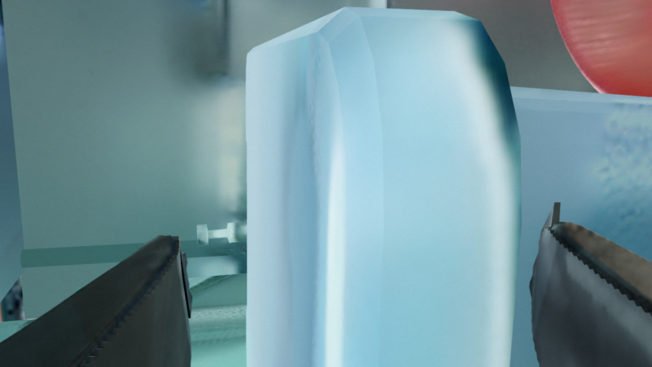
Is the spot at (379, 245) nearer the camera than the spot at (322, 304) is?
yes
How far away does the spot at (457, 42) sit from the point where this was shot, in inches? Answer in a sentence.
I'd estimate 3.5 in.
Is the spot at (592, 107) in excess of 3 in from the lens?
yes
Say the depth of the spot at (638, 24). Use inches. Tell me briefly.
Close to 24.3 in.
